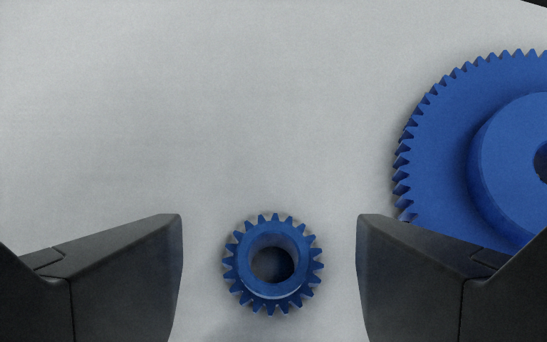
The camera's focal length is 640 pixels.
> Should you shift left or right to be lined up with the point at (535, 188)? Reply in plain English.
In the photo, the point at (535, 188) is found to the right of the gripper.
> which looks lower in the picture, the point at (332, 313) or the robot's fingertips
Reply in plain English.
In the picture, the point at (332, 313) appears lower than the robot's fingertips.
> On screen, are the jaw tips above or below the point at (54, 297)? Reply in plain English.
The jaw tips appear above the point at (54, 297) in the picture.
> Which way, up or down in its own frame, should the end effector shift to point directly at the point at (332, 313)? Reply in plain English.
In gripper coordinates, the vertical direction toward the point at (332, 313) is down.
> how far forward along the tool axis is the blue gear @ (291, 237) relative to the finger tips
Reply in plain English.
The forward offset of the blue gear @ (291, 237) from the gripper's fingertips along the gripper's pointing direction is 0.9 cm.
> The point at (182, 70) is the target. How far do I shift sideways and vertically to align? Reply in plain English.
For a straight-on approach to the point at (182, 70), shift the end effector 2.2 cm to the left and 2.7 cm up.
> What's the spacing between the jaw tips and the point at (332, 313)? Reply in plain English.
From the end effector fingertips to the point at (332, 313) it is 3.5 cm.
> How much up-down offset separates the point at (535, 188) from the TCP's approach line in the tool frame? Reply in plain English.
For the arm to point straight at the point at (535, 188), its up/down shift in the gripper's own frame is 0.7 cm up.
